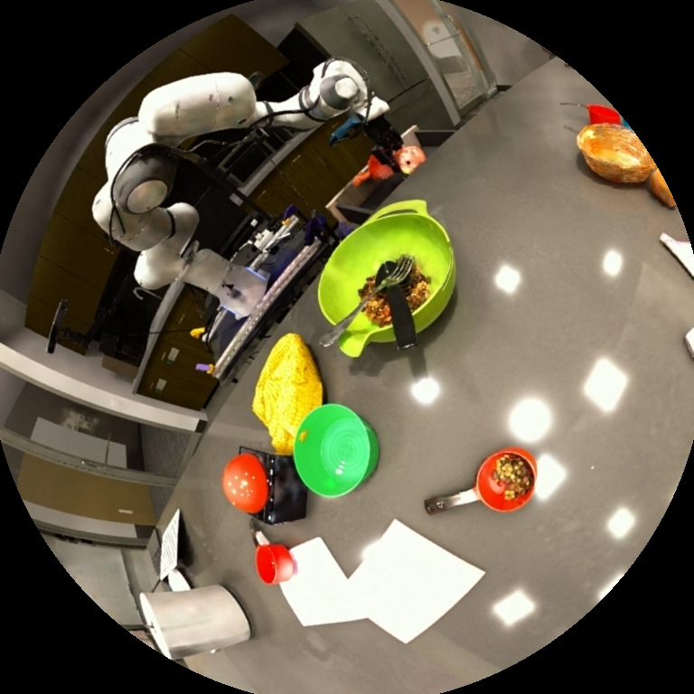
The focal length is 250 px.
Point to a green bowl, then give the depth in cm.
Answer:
(337, 297), 36.6 cm

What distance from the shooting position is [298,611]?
24.4 centimetres

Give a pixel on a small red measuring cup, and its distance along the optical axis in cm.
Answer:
(487, 492), 19.4 cm

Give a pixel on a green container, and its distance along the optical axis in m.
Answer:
[333,470], 0.322 m

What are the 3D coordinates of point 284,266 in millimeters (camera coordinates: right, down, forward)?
(-203, -262, 755)

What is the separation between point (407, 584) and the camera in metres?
0.20

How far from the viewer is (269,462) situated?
299 mm

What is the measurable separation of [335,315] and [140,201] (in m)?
0.35

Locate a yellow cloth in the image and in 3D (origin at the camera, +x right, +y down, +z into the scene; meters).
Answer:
(283, 379), at (-0.094, 0.047, 0.356)

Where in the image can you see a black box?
(278, 492)

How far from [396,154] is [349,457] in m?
0.69

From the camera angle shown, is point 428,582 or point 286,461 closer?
point 428,582

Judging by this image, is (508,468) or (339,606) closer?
(508,468)

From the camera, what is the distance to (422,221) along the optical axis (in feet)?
0.96

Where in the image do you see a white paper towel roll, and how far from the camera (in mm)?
(224, 596), 301 mm

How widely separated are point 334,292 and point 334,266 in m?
0.04

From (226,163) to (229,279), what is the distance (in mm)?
1558

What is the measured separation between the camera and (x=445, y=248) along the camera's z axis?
286 mm

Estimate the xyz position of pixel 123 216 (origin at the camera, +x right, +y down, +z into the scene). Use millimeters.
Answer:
(-396, -231, 265)

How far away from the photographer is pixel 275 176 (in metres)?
1.56

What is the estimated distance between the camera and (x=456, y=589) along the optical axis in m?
0.17

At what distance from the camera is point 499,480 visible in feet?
0.65

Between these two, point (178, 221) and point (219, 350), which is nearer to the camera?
point (178, 221)
